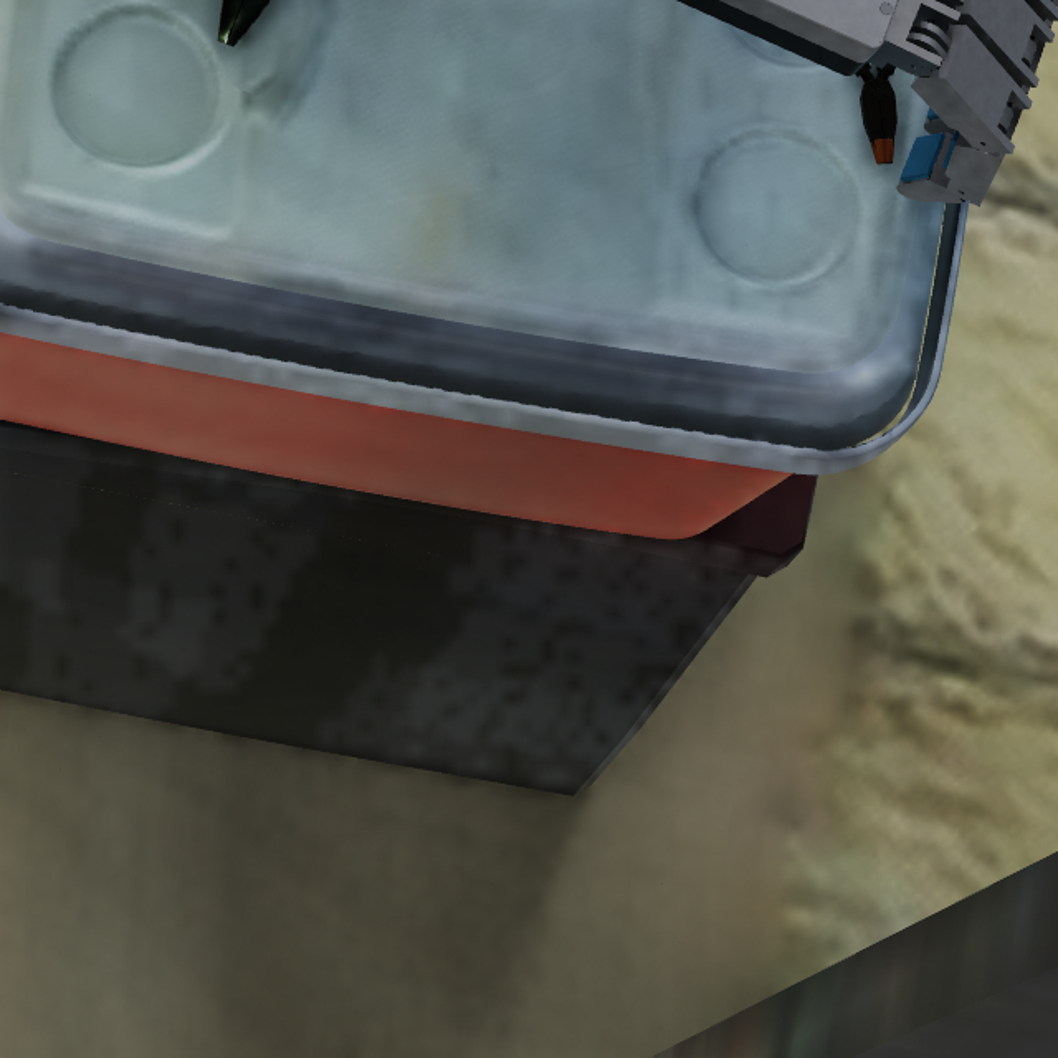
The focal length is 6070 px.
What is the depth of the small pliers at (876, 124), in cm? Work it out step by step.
Real size ≈ 3.9 cm
Edges: (875, 77), (878, 164)
Apparent size = √((878 − 875)² + (164 − 77)²) = 87 px
Distance = focal length × real size / apparent size = 6070 × 3.9 / 87 = 272.1 cm
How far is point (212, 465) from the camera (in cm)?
298.2
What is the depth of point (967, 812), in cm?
366.4
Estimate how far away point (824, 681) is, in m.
3.662
